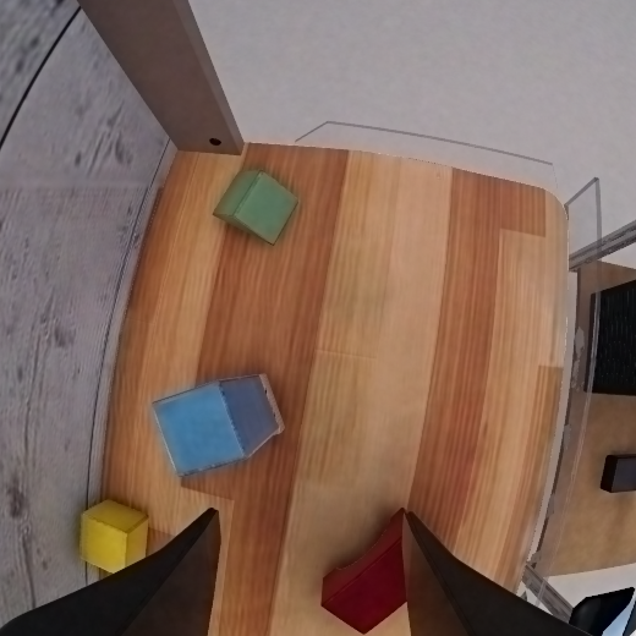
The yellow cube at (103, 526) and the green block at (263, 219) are 0.180m apart.
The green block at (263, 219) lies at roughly 0.203m from the camera.
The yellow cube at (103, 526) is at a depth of 0.170m.
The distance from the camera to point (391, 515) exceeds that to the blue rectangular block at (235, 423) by 0.064m.
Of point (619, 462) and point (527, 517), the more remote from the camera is point (619, 462).
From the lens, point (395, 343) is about 0.204m away.
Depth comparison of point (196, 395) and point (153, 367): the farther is point (153, 367).
